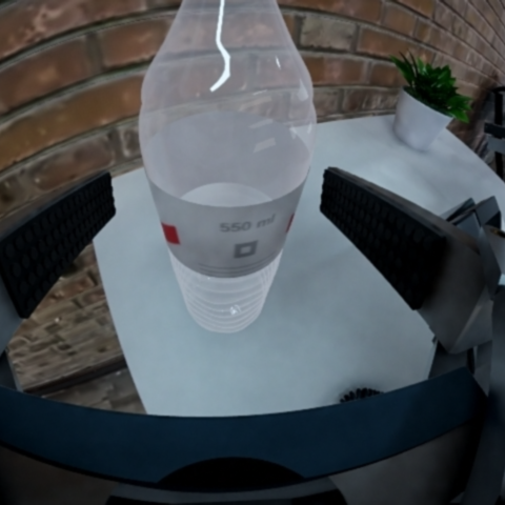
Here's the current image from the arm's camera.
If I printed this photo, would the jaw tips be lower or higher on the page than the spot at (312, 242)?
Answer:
higher
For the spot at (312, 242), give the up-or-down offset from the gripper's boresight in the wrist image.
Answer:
down by 3.3 inches
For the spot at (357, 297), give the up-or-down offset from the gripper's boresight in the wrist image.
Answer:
down by 4.5 inches
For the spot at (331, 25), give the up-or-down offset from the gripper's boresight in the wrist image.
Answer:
up by 7.5 inches
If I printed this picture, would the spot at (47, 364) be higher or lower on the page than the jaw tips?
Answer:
lower
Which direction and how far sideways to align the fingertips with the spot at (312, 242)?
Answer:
right by 3.8 inches
